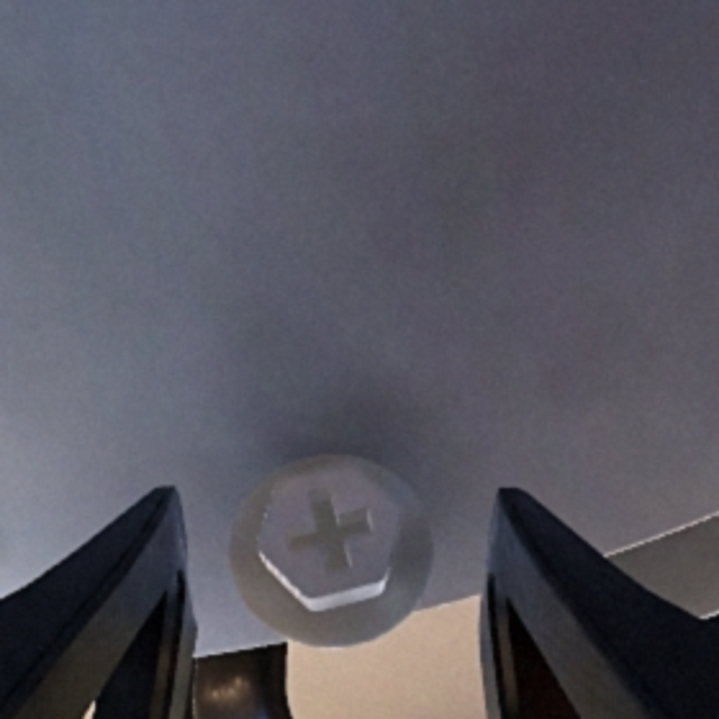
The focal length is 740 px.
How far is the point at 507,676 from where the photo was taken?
93mm

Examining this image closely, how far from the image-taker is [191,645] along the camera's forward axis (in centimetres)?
9.7

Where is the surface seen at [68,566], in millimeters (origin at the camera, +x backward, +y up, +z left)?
(-73, -23, 31)

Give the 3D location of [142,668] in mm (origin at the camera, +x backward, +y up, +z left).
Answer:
(-88, -41, 28)

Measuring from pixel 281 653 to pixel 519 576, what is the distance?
241 millimetres

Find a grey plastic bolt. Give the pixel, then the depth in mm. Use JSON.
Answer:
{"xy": [304, 563], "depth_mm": 105}

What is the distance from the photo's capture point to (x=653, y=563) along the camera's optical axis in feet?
1.611

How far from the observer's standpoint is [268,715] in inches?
10.75

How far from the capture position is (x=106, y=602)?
0.067 metres

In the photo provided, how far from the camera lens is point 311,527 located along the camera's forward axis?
111mm

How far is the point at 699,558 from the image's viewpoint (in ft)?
1.619

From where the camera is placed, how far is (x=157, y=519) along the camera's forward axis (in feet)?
0.290
